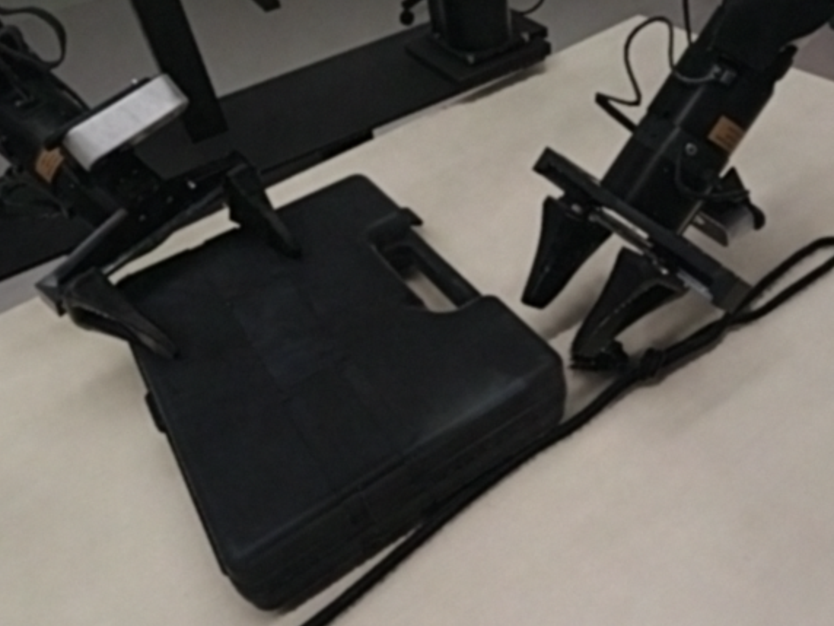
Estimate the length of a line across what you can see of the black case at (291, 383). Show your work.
Physical size ~ 21.6 cm
Edge pixels: (175, 460), (459, 273)
Apparent size = sqrt((459 - 175)**2 + (460 - 273)**2) = 340 px
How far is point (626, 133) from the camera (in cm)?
69.7
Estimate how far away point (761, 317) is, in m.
0.502
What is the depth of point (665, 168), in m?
0.410
